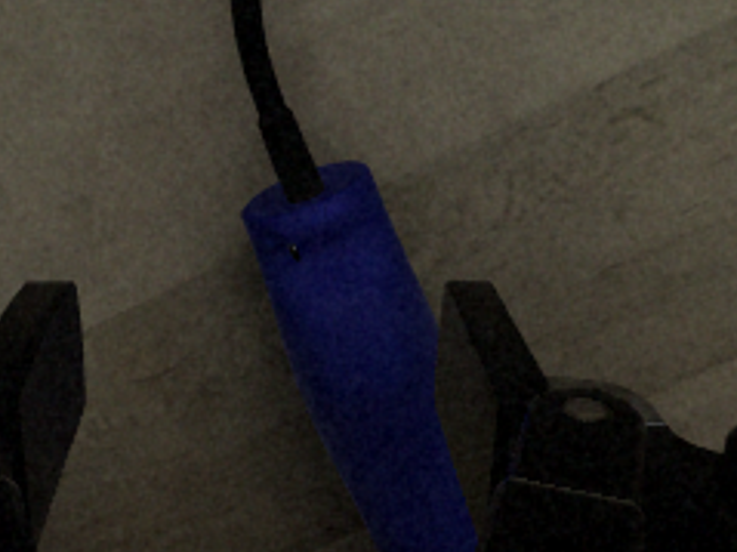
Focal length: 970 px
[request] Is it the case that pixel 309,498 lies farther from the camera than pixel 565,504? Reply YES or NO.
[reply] YES.
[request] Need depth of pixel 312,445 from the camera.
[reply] 0.281 m.
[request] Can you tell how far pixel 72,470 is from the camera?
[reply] 0.271 m.
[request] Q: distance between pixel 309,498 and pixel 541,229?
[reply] 0.102 m.
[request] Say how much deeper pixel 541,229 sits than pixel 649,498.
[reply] 0.175 m.
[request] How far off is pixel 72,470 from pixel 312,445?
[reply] 0.070 m.
